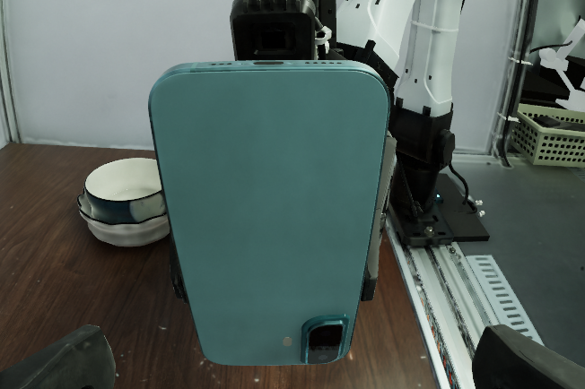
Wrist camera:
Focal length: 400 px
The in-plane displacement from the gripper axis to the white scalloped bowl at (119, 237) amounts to 199mm to the left and 169mm down.
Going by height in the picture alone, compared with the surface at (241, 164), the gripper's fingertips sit lower.
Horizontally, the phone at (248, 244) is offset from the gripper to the left.
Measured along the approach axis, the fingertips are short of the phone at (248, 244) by 56mm.
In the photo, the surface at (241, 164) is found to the left of the gripper.
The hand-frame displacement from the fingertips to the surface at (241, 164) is 16mm to the left, 27mm up and 51mm forward.
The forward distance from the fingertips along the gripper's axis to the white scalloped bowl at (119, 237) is 303mm.
